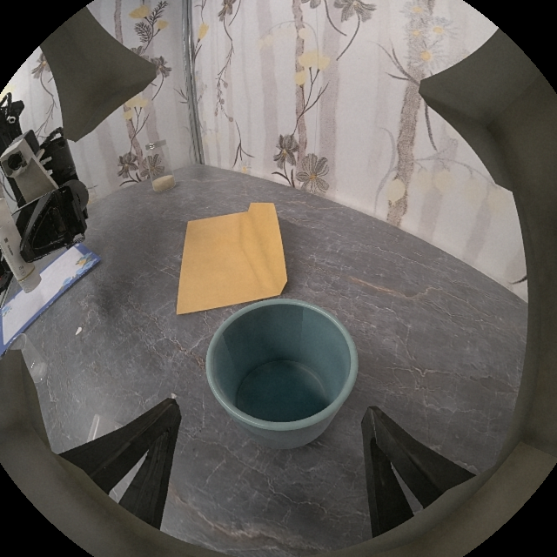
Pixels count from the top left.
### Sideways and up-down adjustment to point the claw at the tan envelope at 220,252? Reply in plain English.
Translate 7.5 centimetres to the left and 2.7 centimetres up.

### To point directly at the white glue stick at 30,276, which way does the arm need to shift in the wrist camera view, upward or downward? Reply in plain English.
Direction: up.

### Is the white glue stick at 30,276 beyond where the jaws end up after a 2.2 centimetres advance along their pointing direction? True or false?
true

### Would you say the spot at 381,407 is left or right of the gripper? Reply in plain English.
The spot at 381,407? right.

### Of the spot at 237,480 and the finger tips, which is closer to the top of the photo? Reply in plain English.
The finger tips are closer to the top edge than the spot at 237,480.

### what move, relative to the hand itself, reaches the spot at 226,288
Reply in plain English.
Head 5.4 centimetres to the left, 0.0 centimetres up and 16.7 centimetres forward.

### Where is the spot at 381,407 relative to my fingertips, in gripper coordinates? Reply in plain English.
The hand-frame displacement from the fingertips to the spot at 381,407 is 8.1 centimetres to the right, 5.0 centimetres down and 4.2 centimetres forward.

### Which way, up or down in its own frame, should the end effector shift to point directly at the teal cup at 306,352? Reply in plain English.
For pointing at the teal cup at 306,352, the required vertical shift in the end effector's frame is down.

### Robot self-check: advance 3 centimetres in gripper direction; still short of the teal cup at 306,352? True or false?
true

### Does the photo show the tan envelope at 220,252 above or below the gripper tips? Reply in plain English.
In the photo, the tan envelope at 220,252 is above the gripper tips.

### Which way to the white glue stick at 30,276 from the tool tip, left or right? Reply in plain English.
Left, I think.

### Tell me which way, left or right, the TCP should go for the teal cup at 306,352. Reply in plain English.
right

